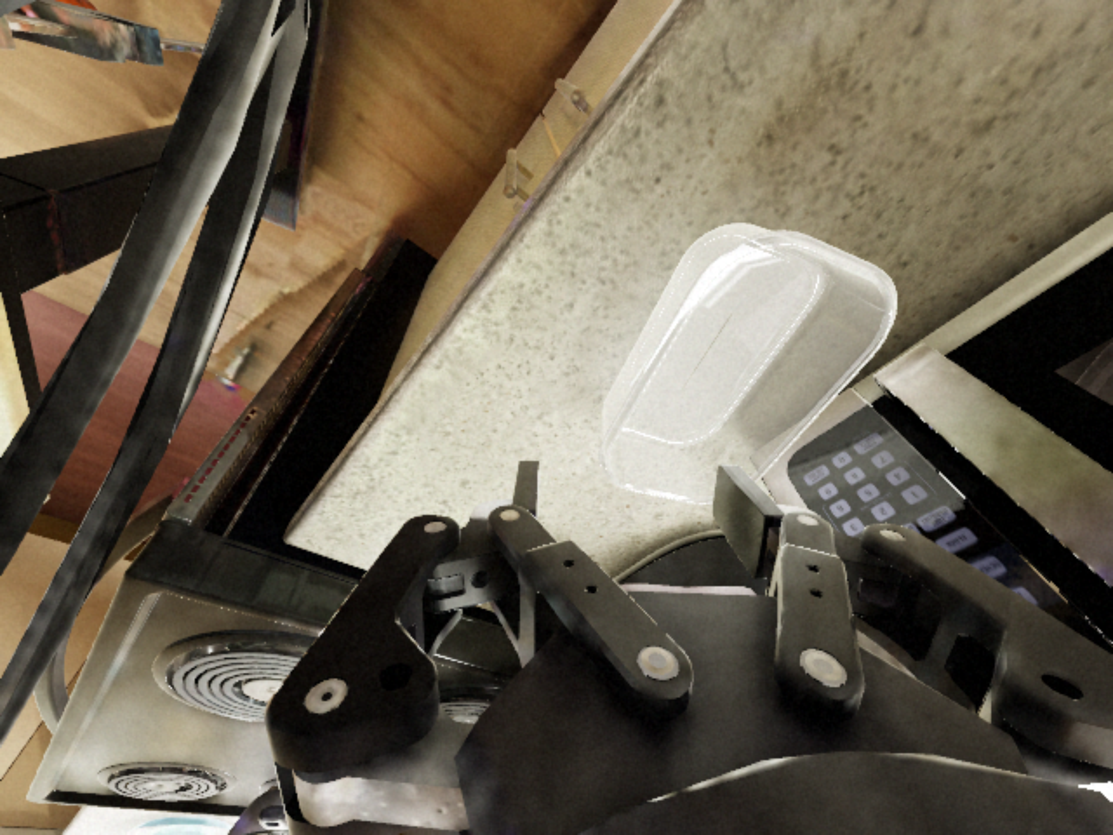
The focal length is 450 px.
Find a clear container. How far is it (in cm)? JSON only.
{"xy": [748, 387], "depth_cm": 36.0}
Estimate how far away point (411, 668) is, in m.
0.07
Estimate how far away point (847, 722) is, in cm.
6.7
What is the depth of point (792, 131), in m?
0.25
